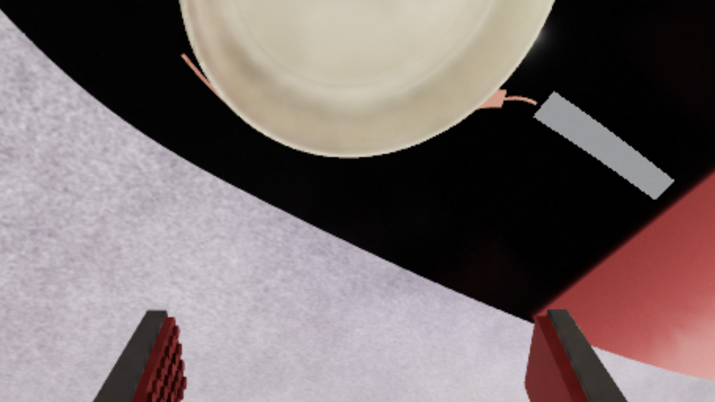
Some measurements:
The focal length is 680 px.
Input: pointing at the surface at (344, 32): required horizontal and vertical move
[1] left: 0.1 inches; down: 1.0 inches
[2] left: 0.1 inches; up: 1.0 inches
Output: 2
Input: pointing at the surface at (257, 57): required horizontal and vertical move
[1] right: 1.9 inches; up: 0.6 inches
[2] left: 1.9 inches; up: 0.6 inches
Output: 2
